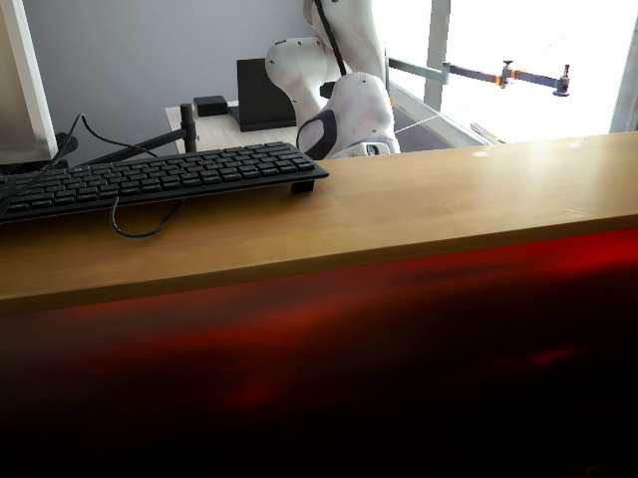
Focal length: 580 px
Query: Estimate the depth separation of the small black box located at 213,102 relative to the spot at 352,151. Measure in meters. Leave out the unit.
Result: 1.44
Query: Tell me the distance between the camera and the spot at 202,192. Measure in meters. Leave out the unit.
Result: 0.54
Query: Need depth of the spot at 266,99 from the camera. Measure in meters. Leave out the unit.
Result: 2.04
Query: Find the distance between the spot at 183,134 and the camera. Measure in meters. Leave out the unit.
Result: 1.66
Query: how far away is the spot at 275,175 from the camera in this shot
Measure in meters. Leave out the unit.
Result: 0.57
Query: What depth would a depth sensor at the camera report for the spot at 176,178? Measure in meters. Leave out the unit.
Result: 0.56
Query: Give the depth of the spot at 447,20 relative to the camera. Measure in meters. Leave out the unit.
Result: 1.92
